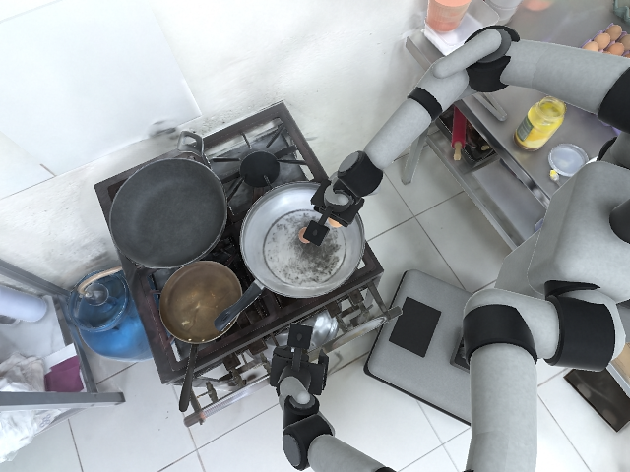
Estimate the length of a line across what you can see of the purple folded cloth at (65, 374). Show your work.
Real span: about 13.0 cm
Opposite edges: (45, 377), (79, 373)
Apparent span = sqrt((79 - 45)^2 + (377 - 373)^2) = 34 px
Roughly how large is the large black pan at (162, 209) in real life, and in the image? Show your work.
Real span: about 31.5 cm
Opposite edges: (109, 213), (227, 213)
Apparent span = 227 - 109 = 118 px
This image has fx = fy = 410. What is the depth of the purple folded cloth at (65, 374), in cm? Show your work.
Depth = focal length * real span / apparent span = 410 * 13.0 / 34 = 156.8 cm
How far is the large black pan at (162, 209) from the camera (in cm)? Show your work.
Depth = focal length * real span / apparent span = 410 * 31.5 / 118 = 109.4 cm
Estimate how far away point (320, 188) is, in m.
0.892
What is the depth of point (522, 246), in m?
0.852
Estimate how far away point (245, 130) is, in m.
1.309
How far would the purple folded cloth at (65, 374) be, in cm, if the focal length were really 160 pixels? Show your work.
Depth = focal length * real span / apparent span = 160 * 13.0 / 34 = 61.2 cm
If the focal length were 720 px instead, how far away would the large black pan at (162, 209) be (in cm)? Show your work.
Depth = focal length * real span / apparent span = 720 * 31.5 / 118 = 192.2 cm
